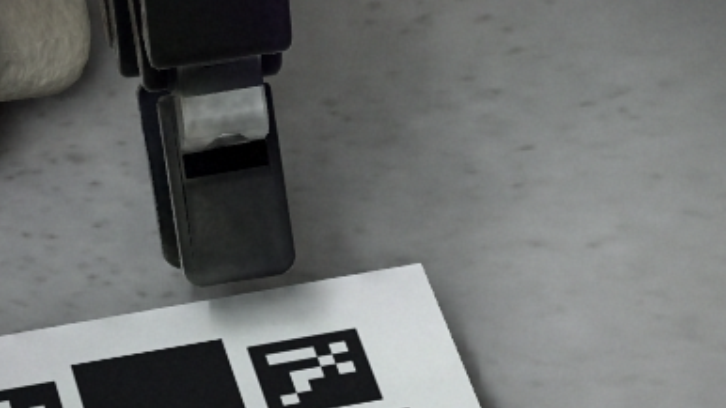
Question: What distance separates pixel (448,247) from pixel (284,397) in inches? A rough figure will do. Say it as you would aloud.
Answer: Four inches

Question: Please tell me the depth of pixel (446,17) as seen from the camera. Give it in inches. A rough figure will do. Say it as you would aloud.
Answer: Thirty-eight inches

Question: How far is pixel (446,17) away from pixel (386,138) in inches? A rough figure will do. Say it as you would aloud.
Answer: Two inches

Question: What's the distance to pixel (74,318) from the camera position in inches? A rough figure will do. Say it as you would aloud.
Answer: Thirty-five inches

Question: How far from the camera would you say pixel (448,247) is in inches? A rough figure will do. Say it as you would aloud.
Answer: Thirty-six inches

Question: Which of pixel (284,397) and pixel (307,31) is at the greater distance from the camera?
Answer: Pixel (307,31)

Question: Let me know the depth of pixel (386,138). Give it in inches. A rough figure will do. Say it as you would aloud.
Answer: Thirty-seven inches

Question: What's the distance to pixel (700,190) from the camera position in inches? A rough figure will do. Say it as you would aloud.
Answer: Thirty-six inches

